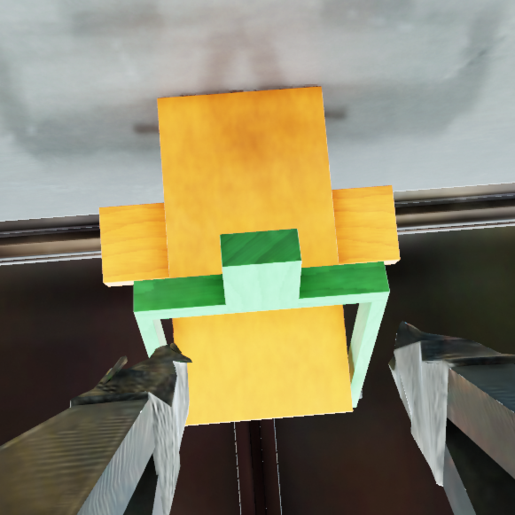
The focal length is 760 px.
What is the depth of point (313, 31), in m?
0.204
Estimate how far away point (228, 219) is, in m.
0.235
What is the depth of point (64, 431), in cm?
10.6
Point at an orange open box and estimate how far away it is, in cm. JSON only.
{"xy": [276, 286], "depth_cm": 18.1}
